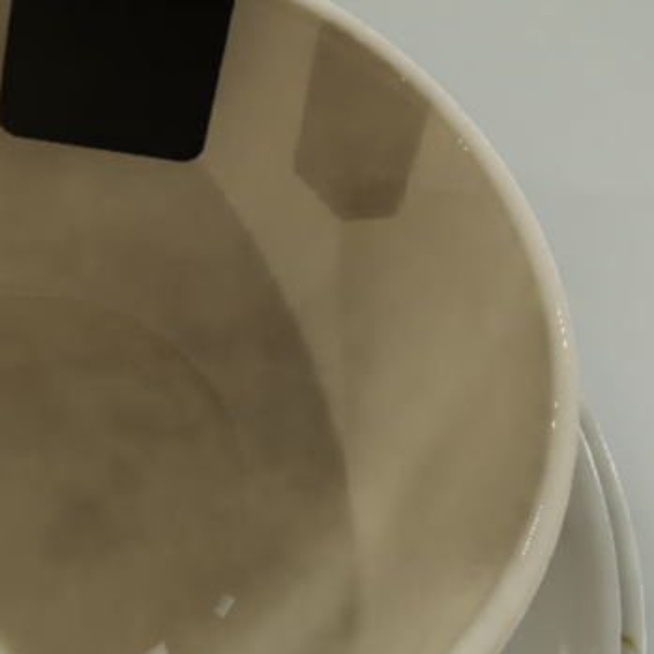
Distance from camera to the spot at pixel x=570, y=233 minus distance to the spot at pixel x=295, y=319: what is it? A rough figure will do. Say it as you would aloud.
Three inches.

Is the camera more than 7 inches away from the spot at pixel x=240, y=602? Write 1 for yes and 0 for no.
1

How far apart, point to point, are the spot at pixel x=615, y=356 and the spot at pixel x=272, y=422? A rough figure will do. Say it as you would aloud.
Three inches.

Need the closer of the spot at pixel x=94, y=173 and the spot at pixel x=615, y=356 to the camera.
The spot at pixel x=94, y=173.

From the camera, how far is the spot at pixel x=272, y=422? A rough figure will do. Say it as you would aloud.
Ten inches.

